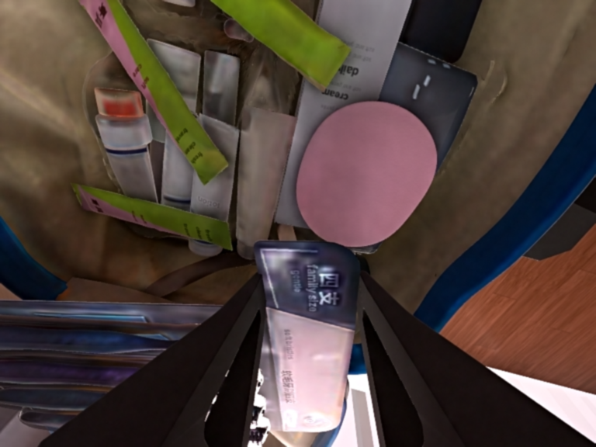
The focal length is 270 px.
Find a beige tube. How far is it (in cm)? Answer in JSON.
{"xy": [260, 142], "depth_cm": 17.6}
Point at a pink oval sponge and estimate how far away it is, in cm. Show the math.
Pixel: (375, 191)
Endpoints: (320, 237), (405, 109)
Apparent size = sqrt((405 - 320)**2 + (237 - 109)**2) = 154 px
True size ~ 9.9 cm
Depth = focal length * true size / apparent size = 270 * 9.9 / 154 = 17.4 cm
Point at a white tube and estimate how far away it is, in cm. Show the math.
Pixel: (135, 181)
Endpoints: (115, 175), (152, 169)
Apparent size = sqrt((152 - 115)**2 + (175 - 169)**2) = 37 px
True size ~ 2.5 cm
Depth = focal length * true size / apparent size = 270 * 2.5 / 37 = 18.2 cm
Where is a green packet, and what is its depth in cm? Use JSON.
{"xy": [279, 17], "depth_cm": 14.1}
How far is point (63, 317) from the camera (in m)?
0.131
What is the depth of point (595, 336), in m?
1.328
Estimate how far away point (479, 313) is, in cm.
130.1
